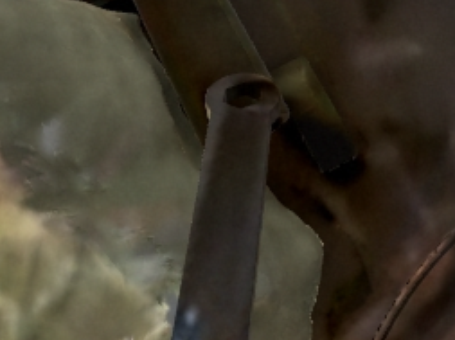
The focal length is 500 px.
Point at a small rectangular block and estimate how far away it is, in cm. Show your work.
Position in the image: (310, 98)
Endpoints: (286, 64), (341, 165)
Size in pixels = sqrt((341 - 286)^2 + (165 - 64)^2) = 115 px
Physical size: about 6.2 cm
Distance from the camera = focal length * physical size / size in pixels = 500 * 6.2 / 115 = 27.0 cm
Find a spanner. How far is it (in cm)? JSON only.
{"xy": [223, 232], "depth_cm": 14.4}
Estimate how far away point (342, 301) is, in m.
0.25
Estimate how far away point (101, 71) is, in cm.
22.5
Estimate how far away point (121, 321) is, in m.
0.17
